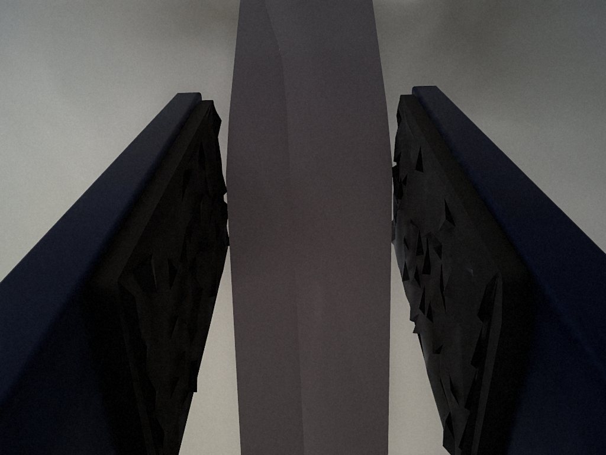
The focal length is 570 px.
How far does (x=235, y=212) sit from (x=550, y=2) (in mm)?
114

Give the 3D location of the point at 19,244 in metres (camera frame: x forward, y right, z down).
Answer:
(0.156, -0.078, 0.005)

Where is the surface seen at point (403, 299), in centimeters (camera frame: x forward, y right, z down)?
(12.9, 2.3, 1.6)

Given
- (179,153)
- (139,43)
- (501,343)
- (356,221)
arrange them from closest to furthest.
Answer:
(501,343), (179,153), (356,221), (139,43)

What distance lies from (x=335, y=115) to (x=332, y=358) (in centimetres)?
3.8

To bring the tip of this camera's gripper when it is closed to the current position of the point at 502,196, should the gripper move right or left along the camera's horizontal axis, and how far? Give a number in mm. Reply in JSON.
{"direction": "right", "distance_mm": 17}

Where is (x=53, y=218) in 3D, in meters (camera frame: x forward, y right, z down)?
(0.147, -0.064, -0.002)

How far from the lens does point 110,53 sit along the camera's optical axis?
0.133 meters

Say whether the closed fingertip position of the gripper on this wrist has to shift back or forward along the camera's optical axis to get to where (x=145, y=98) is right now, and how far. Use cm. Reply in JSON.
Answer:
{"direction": "forward", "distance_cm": 4.1}

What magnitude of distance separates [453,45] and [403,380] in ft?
0.269

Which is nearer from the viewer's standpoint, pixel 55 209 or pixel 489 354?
pixel 489 354

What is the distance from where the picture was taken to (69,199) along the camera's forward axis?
0.142m

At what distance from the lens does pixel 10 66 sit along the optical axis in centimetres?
13.9

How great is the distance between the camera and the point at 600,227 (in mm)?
128

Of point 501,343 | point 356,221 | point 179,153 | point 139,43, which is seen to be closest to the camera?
point 501,343

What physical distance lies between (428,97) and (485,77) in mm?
68

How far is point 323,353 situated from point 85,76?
3.59 inches

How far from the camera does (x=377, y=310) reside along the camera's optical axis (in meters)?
0.083

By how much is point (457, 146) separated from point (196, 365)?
0.124ft

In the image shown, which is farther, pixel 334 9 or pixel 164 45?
pixel 164 45

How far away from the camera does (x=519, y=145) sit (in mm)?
133

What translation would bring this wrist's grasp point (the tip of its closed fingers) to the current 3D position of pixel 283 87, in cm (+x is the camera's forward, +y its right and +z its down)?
(0.5, -0.4, -1.5)

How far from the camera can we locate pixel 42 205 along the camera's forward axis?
0.484ft

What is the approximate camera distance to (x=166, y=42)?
13.3cm

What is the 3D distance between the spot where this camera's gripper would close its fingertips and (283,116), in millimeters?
11

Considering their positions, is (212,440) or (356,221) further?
(212,440)

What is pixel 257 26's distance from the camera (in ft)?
0.325
